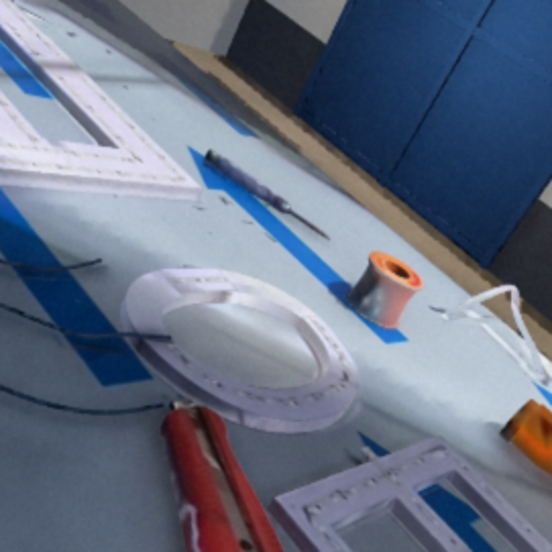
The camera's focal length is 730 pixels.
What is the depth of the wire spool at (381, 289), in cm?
52.3
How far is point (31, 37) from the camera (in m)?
0.65
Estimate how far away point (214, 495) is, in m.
0.30
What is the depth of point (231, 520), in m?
0.29
